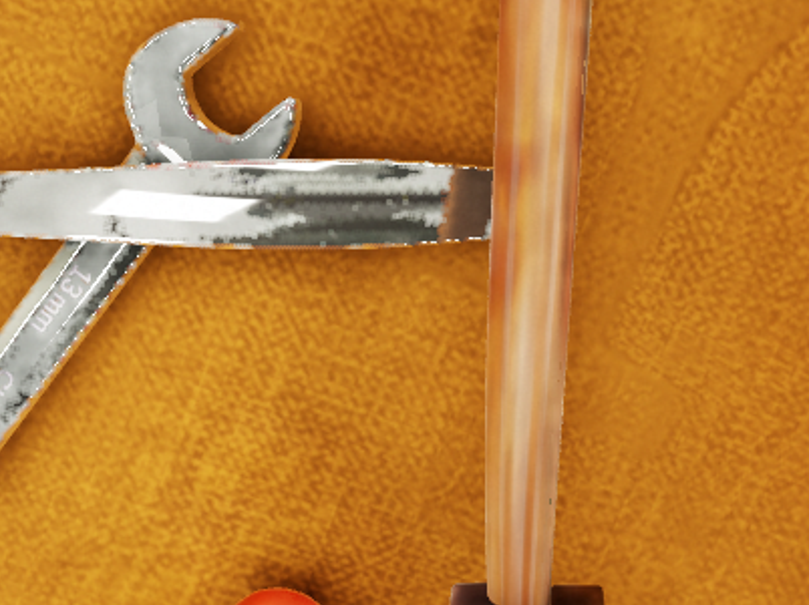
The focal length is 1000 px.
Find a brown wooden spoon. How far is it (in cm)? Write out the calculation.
Position in the image: (548, 189)
Edge pixels: (489, 286), (571, 290)
Span in pixels = sqrt((571 - 489)**2 + (290 - 286)**2) = 82 px
True span ~ 1.1 cm
Depth = focal length * true span / span in pixels = 1000 * 1.1 / 82 = 13.4 cm
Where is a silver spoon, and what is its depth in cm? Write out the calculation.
Position in the image: (327, 195)
Edge pixels: (191, 163), (191, 247)
Span in pixels = 247 - 163 = 84 px
True span ~ 1.3 cm
Depth = focal length * true span / span in pixels = 1000 * 1.3 / 84 = 15.5 cm
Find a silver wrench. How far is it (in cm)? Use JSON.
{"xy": [23, 366], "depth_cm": 16.6}
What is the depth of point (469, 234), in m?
0.163
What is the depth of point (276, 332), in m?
0.171
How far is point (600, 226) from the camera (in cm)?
16.7
